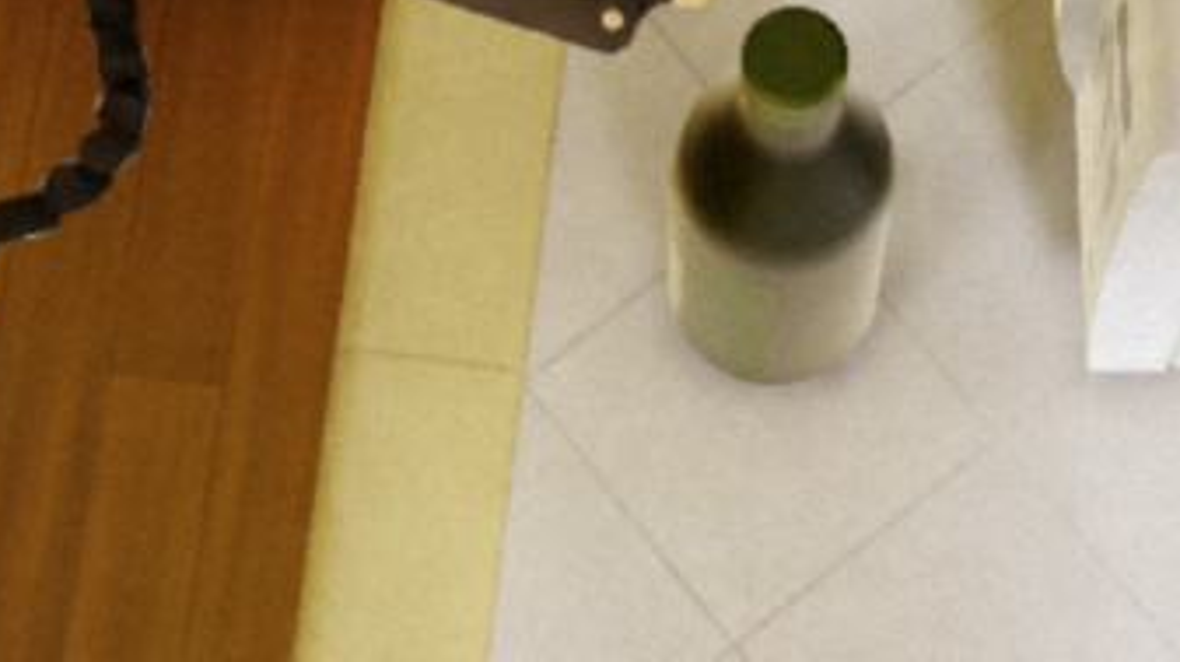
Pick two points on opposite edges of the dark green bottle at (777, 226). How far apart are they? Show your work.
Physical size: about 6.5 cm
Edges: (669, 212), (885, 240)
Size in pixels = sqrt((885 - 669)^2 + (240 - 212)^2) = 218 px
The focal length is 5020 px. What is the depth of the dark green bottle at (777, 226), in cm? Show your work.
Depth = focal length * physical size / size in pixels = 5020 * 6.5 / 218 = 149.7 cm
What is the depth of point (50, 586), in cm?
245.4
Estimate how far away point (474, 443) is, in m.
1.598
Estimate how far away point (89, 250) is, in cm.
251.2
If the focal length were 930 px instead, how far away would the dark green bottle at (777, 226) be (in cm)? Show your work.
Depth = focal length * physical size / size in pixels = 930 * 6.5 / 218 = 27.7 cm
